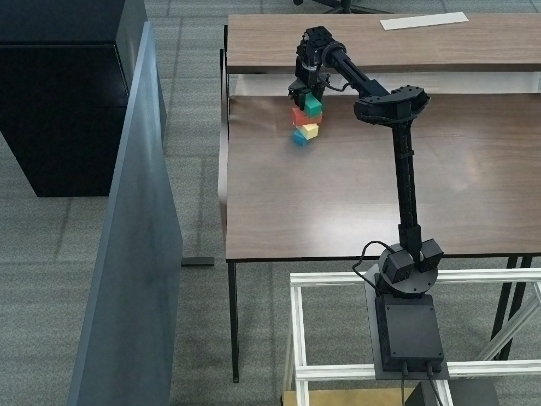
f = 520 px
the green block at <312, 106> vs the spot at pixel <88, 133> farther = The spot at pixel <88, 133>.
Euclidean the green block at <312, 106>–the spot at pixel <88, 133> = 0.9 m.
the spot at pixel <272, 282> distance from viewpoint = 1.8 m.
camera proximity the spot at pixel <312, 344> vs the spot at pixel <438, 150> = The spot at pixel <438, 150>.
